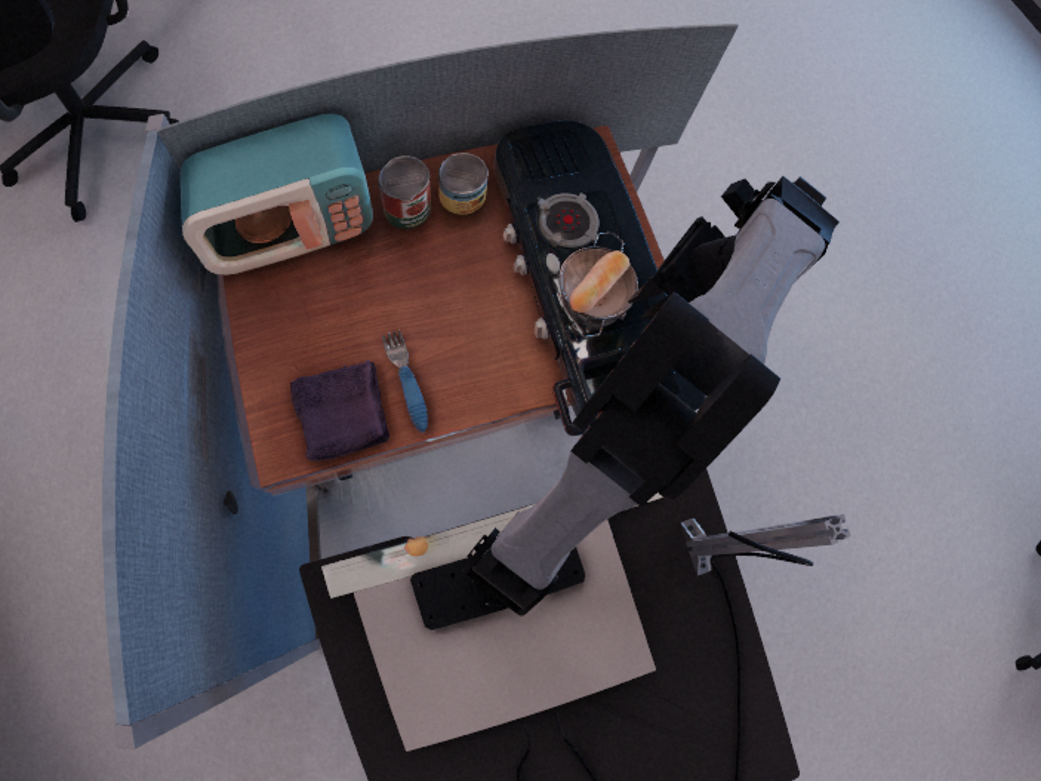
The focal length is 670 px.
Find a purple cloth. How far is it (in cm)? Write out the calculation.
Pixel: (347, 393)
Opposite edges: (300, 421), (380, 400)
Apparent size = sqrt((380 - 300)^2 + (421 - 400)^2) = 83 px
Physical size: about 10.2 cm
Depth = focal length * physical size / apparent size = 670 * 10.2 / 83 = 82.3 cm
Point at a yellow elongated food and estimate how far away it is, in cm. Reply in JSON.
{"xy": [598, 282], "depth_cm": 77.5}
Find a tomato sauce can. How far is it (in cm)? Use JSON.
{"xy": [409, 196], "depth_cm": 79.1}
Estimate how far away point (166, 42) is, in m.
1.67
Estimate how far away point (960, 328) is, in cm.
183.1
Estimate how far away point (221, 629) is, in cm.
80.0
